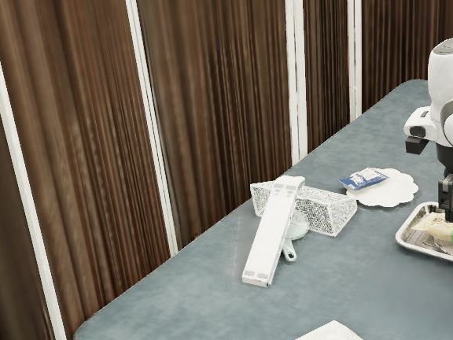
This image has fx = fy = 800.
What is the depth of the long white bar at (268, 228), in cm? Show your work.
Actual size ~ 6.0 cm
Endpoints: (259, 225), (286, 234)
Size in pixels = sqrt((286 - 259)**2 + (234 - 225)**2) = 28 px
Distance = focal length * actual size / size in pixels = 800 * 6.0 / 28 = 171.4 cm
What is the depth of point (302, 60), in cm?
198.6
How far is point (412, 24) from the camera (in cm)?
251.9
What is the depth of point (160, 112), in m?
1.709
